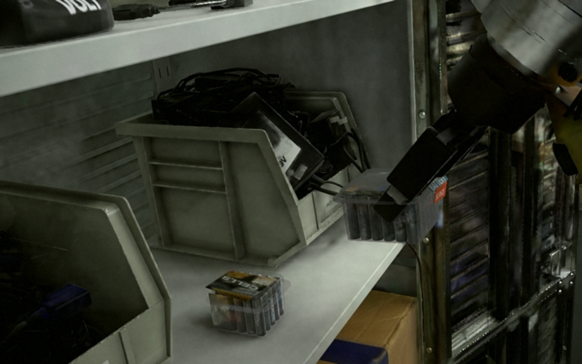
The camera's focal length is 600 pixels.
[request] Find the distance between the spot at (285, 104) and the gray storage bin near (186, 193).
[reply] 20.3cm.
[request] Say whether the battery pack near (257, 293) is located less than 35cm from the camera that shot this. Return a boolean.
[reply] False
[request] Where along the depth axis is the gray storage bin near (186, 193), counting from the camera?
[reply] 80.6cm.
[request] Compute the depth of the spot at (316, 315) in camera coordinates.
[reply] 64.3cm.
